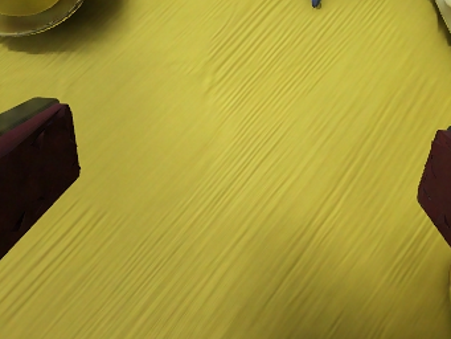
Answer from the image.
> Tell me the sideways distance I'd have to cover to line up with point <187, 246>. Tell me briefly.
Probably 0.042 m to the left.
> How far to go forward till I'm level with point <187, 246>? Tell me briefly.
Approximately 0.097 m.
> Say whether I should move up or down, in my camera's view, to point at point <187, 246>. Tell me briefly.
The answer is down.
